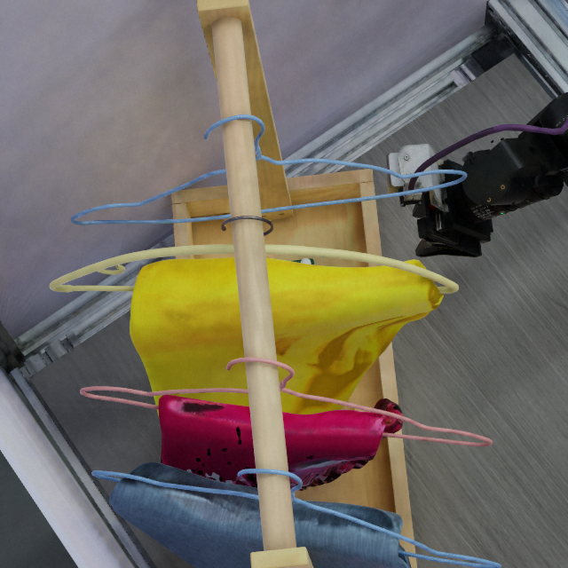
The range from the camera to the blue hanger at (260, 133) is 1.83 metres.
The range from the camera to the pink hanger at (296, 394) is 1.82 metres.
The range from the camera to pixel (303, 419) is 1.92 metres.
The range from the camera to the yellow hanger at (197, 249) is 1.84 metres.
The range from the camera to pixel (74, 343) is 2.36 metres.
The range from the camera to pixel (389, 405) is 2.07 metres.
